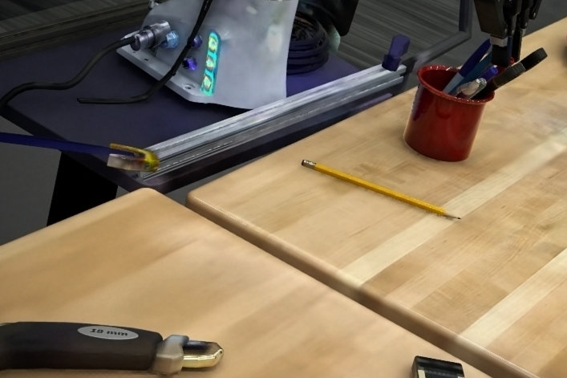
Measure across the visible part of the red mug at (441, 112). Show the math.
Actual size ≈ 7.9 cm
Opposite edges: (413, 101), (478, 128)
Apparent size = sqrt((478 - 413)^2 + (128 - 101)^2) = 70 px
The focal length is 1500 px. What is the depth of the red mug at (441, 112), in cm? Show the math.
Depth = focal length * actual size / apparent size = 1500 * 7.9 / 70 = 169.3 cm
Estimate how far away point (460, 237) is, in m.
1.523
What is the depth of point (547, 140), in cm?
181.2
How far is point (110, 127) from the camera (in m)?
1.734
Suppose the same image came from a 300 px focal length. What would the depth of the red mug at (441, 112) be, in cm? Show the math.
Depth = focal length * actual size / apparent size = 300 * 7.9 / 70 = 33.9 cm
